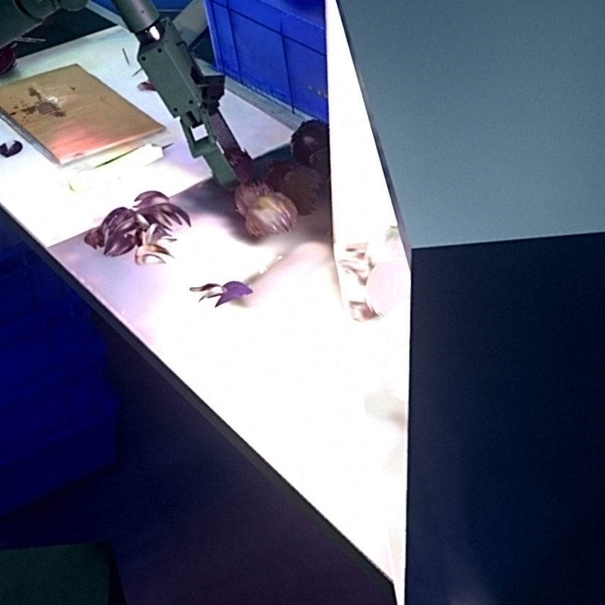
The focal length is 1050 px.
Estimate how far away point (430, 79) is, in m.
0.805
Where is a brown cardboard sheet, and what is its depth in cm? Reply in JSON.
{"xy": [40, 107], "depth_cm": 168.7}
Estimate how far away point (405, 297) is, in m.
1.125
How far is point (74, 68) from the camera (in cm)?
180.7
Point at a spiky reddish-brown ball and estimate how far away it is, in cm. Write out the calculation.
Location: (260, 216)
Edge pixels: (245, 218), (296, 210)
Size in the image = √((296 − 245)² + (218 − 210)²) = 52 px
Real size ≈ 6.6 cm
Depth = focal length × real size ÷ size in the image = 1050 × 6.6 ÷ 52 = 133.3 cm
